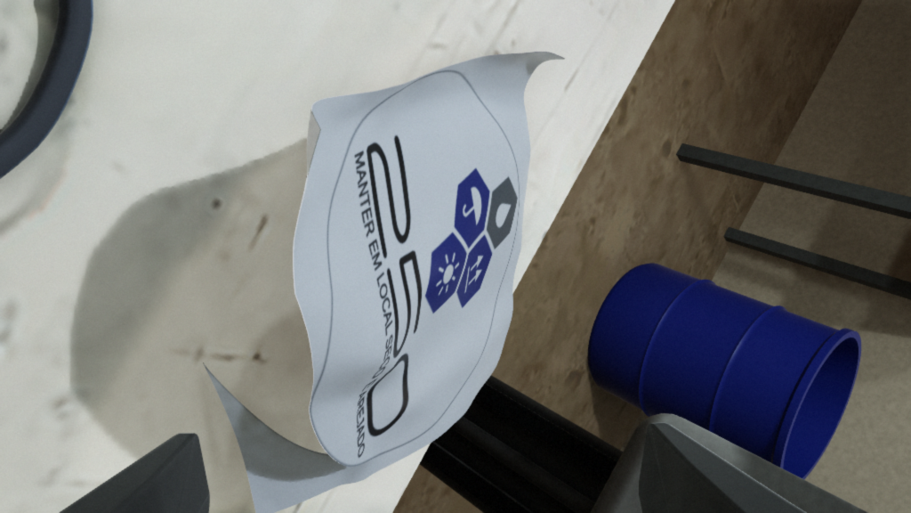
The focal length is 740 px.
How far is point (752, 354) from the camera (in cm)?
191.8
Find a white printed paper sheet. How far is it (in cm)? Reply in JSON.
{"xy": [380, 316], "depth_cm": 18.6}
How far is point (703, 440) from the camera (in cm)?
41.9
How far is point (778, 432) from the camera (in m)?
1.83
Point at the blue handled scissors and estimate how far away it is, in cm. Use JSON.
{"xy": [54, 75], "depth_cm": 15.1}
